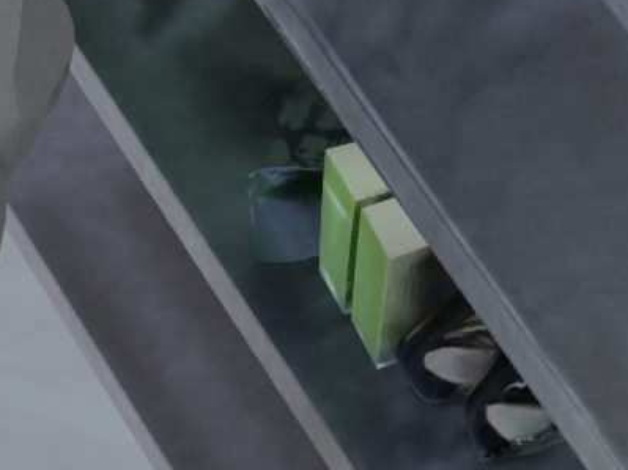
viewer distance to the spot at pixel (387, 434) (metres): 2.4
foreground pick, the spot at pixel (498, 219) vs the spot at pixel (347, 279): spot at pixel (498, 219)
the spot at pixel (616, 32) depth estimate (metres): 2.2
